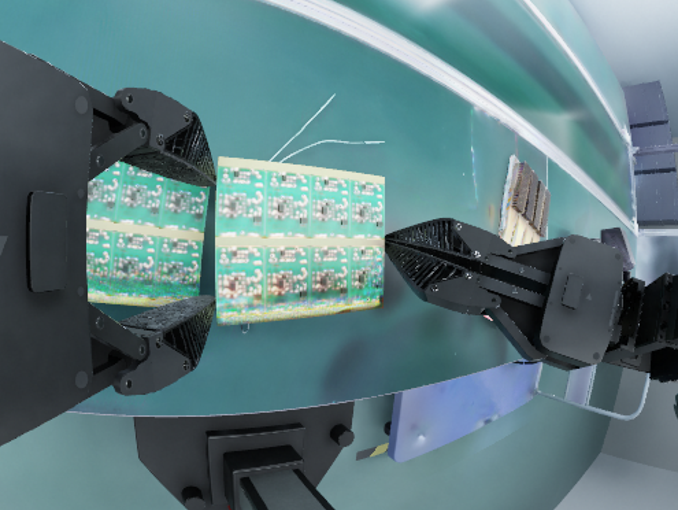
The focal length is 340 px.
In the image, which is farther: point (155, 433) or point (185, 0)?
point (155, 433)

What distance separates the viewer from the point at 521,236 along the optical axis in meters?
0.475

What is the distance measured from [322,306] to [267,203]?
76mm

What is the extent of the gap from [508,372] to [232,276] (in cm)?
169.7

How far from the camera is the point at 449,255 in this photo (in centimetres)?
22.8

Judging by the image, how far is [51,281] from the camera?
5.5 cm

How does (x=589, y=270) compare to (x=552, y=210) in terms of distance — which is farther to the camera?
(x=552, y=210)

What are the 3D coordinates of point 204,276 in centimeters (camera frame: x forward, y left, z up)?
(25.5, 10.7, -1.7)

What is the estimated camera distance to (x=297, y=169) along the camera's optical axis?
209 millimetres

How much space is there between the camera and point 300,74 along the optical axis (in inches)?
11.41

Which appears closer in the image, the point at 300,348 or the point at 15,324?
the point at 15,324

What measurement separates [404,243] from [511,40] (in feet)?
1.838

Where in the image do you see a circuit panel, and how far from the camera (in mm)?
(269, 225), 201 mm

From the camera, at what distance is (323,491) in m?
1.180

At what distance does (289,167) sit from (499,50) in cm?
51.4

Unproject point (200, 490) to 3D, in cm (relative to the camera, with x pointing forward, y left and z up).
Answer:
(65.3, 34.7, -58.1)

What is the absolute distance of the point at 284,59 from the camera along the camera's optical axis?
280mm

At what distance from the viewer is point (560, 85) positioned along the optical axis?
2.073ft
